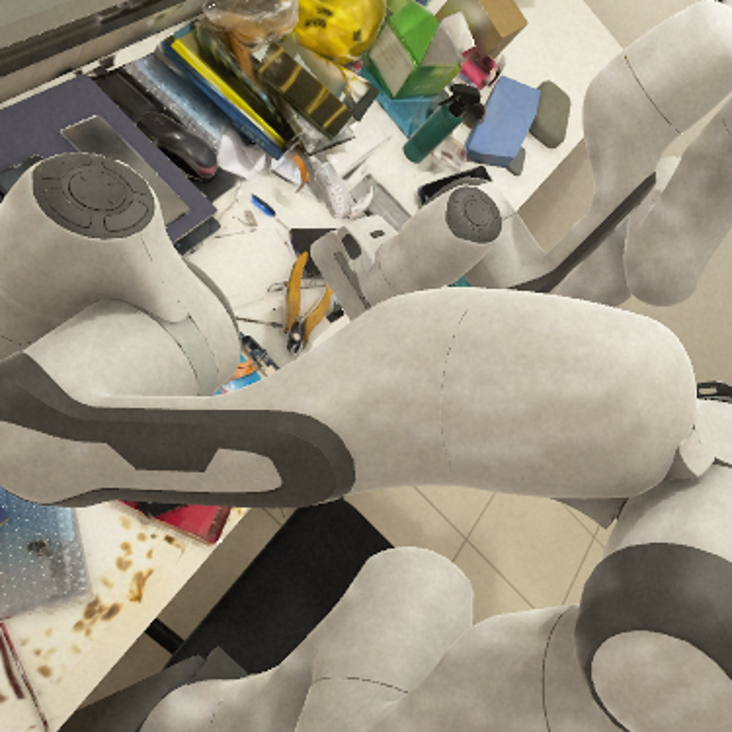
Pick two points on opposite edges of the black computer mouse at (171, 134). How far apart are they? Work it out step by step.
Real size ≈ 11.4 cm
Edge pixels: (148, 111), (212, 175)
Apparent size = √((212 - 148)² + (175 - 111)²) = 91 px
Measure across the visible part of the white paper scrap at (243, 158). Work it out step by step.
Real size ≈ 7.0 cm
Edge pixels: (218, 143), (261, 169)
Apparent size = √((261 - 218)² + (169 - 143)²) = 50 px
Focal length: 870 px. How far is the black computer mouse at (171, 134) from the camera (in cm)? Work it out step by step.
Depth = focal length · real size / apparent size = 870 · 11.4 / 91 = 109.0 cm
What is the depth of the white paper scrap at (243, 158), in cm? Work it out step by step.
Depth = focal length · real size / apparent size = 870 · 7.0 / 50 = 121.8 cm
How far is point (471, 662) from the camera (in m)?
0.55
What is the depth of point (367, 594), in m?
0.66
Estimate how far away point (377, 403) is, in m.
0.44
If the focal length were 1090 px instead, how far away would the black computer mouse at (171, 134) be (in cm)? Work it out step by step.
Depth = focal length · real size / apparent size = 1090 · 11.4 / 91 = 136.5 cm
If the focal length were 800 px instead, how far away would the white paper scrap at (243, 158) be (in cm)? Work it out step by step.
Depth = focal length · real size / apparent size = 800 · 7.0 / 50 = 112.0 cm
